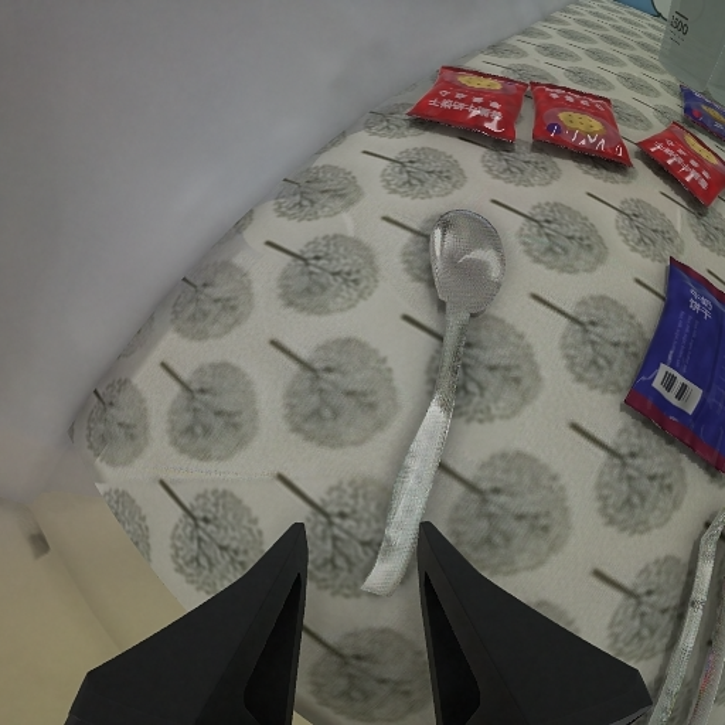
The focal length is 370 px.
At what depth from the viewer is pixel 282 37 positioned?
0.16 meters

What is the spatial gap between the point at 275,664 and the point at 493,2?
19.07 inches

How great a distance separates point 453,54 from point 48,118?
32.0 cm

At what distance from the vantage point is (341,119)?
0.22 metres

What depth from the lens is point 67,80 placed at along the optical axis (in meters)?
0.09

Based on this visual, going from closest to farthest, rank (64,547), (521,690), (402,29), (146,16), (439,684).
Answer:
(521,690), (439,684), (146,16), (64,547), (402,29)

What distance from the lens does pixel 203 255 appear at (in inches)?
8.15

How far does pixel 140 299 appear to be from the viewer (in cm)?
18.8

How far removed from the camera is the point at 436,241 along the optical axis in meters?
0.16

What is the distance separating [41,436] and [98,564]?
0.350 ft

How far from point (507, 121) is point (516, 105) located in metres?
0.03

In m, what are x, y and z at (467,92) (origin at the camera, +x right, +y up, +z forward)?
(0.075, 0.191, 0.206)

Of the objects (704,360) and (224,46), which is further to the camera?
(224,46)

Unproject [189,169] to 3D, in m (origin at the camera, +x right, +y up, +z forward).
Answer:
(-0.096, 0.107, 0.170)

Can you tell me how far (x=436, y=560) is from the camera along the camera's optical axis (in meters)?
0.07

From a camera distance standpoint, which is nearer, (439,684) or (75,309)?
(439,684)

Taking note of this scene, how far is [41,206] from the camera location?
11.8cm
